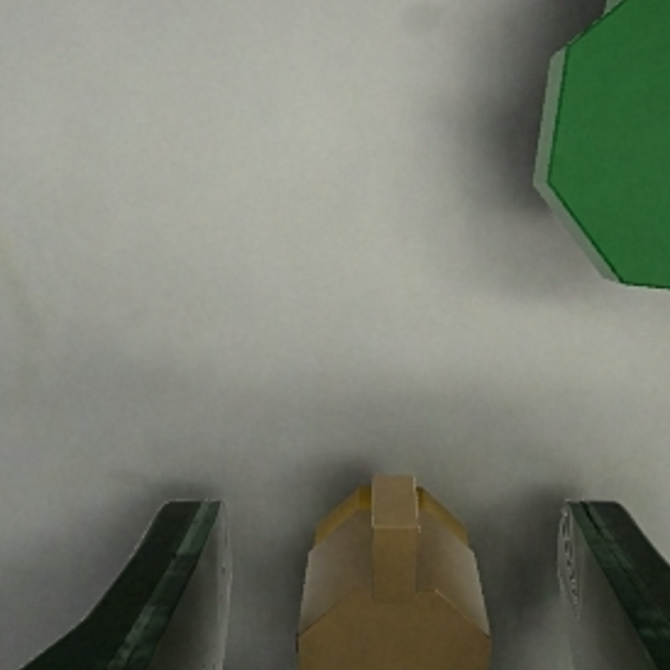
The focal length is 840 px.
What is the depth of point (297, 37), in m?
0.100
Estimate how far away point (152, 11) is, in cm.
9.9
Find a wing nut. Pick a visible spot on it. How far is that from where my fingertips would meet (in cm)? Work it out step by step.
Where the fingertips would meet: pixel (383, 598), depth: about 11.3 cm
Wing nut: pixel (416, 649), depth: about 9.5 cm
Forward = object depth - fingertip depth = 9.5 - 11.3 = -1.8 cm
Right of the fingertips: about 0.4 cm
Down from the fingertips: about 0.1 cm
Straight-line distance = sqrt(forward^2 + right^2 + down^2) = sqrt((-1.8)^2 + 0.4^2 + 0.1^2) = 1.8 cm
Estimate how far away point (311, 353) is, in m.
0.112
